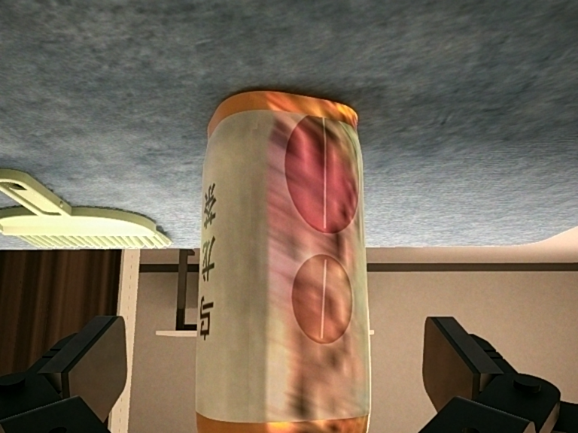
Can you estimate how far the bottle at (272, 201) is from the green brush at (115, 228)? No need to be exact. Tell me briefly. Best guess: 25cm.
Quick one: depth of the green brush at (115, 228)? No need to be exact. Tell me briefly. Roughly 40cm.
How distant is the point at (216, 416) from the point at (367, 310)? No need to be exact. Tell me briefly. Somewhere around 7cm.
